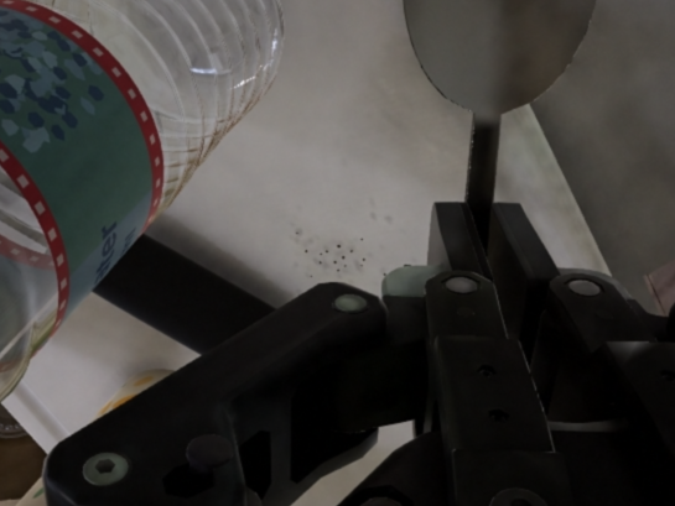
<question>Camera-wise, pixel (242,188) or pixel (368,344), which is closer? Answer in a sentence.</question>
<answer>The nearer one is pixel (368,344).</answer>
<question>what is distance of pixel (440,282) to the camera
Measure in centimetres. No need to be exact. Answer in a sentence.</question>
<answer>The depth is 13 centimetres.</answer>
<question>Estimate the camera's range to pixel (245,278). Measure in centimetres. No need to be exact. Tell me briefly.</question>
<answer>Approximately 30 centimetres.</answer>
<question>Which of the two, pixel (390,135) or pixel (45,53), is further from the camera? Answer in a sentence.</question>
<answer>I'd go with pixel (390,135).</answer>
